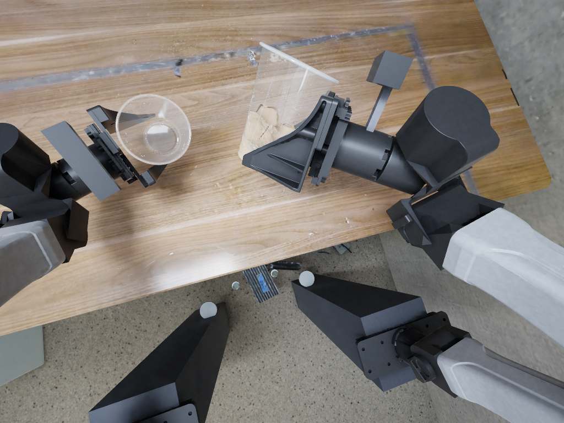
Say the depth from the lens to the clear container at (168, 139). 46.9 cm
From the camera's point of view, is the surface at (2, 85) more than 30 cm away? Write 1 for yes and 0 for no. 1
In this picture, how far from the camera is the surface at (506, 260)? 20.5 cm
